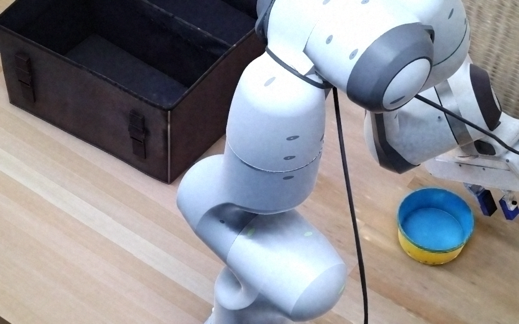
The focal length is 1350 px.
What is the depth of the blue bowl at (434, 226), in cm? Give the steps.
Actual size ~ 11.6 cm
Edge pixels: (397, 220), (473, 220)
Size in pixels = 473 - 397 = 76 px
Depth = focal length * actual size / size in pixels = 1350 * 11.6 / 76 = 206.1 cm
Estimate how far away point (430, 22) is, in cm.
148.4
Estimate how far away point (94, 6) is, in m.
2.244
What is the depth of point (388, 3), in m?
1.428
